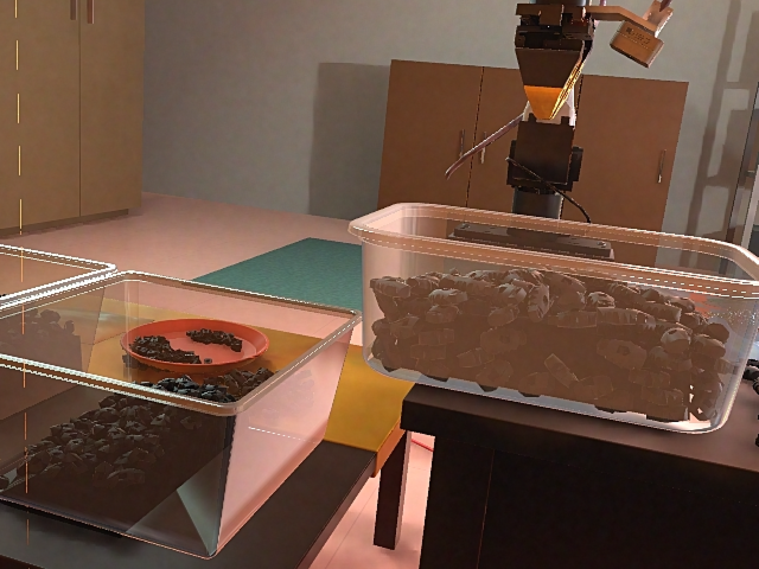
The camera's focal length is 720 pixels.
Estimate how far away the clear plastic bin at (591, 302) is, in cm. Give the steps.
Physical size ≈ 20.6 cm
Opposite edges: (361, 287), (752, 343)
Size in the image = √((752 - 361)² + (343 - 287)²) = 395 px
Distance = focal length × physical size / size in the image = 720 × 20.6 / 395 = 37.5 cm
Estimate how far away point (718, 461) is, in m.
0.36
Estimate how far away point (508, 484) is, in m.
0.41
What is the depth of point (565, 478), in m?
0.40
